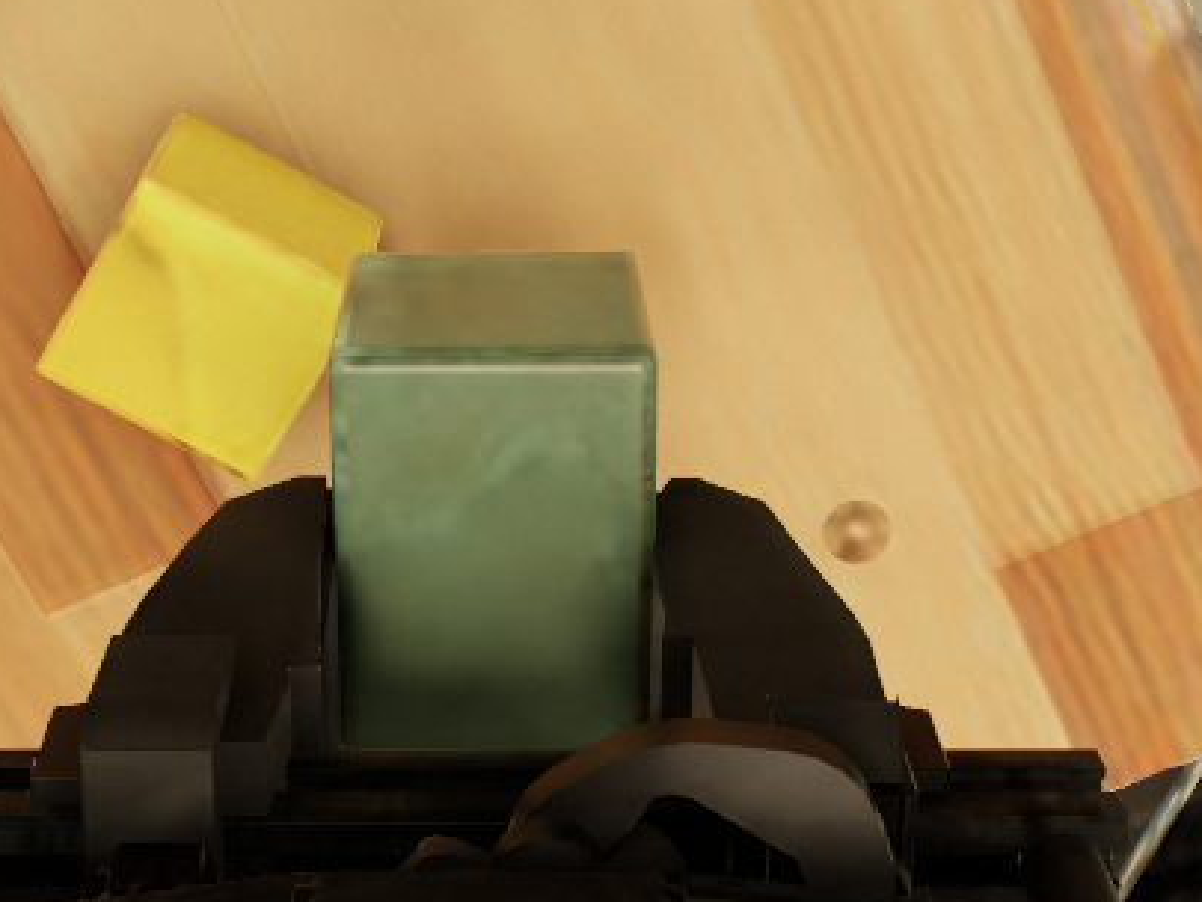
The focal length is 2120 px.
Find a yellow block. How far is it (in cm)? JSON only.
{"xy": [200, 339], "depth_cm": 24.6}
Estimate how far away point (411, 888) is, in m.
0.146
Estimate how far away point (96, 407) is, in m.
0.279
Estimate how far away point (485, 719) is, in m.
0.200
